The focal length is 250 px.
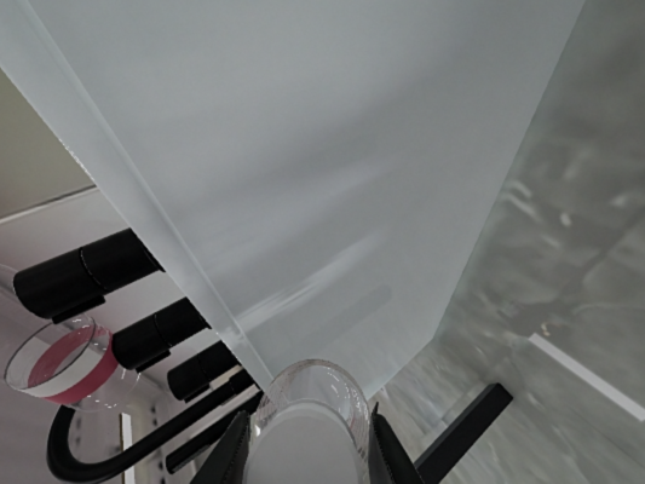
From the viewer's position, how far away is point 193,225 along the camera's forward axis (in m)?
0.189

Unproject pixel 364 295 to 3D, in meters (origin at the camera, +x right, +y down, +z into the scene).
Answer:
(0.070, 0.091, 0.431)

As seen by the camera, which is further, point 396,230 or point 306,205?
point 396,230

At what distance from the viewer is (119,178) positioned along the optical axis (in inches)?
5.54

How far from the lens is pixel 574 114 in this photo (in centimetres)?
39.0

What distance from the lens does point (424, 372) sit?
46.27 inches

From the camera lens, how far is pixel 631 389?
0.499 meters

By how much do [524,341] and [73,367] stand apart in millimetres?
847

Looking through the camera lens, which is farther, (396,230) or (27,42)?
(396,230)

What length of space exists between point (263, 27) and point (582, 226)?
569 mm

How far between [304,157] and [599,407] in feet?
2.699

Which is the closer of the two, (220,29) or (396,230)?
(220,29)

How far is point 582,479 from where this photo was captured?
0.696 m

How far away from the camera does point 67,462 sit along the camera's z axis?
13.28 inches

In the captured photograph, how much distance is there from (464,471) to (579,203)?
1.527 m

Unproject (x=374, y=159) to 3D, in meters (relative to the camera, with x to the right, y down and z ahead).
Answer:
(0.053, -0.086, 0.265)

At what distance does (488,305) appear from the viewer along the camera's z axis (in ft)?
2.264

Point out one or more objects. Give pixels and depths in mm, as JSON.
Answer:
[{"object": "black knob handle", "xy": [186, 384], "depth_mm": 307}, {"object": "black curved tub spout", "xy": [148, 444], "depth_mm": 344}]
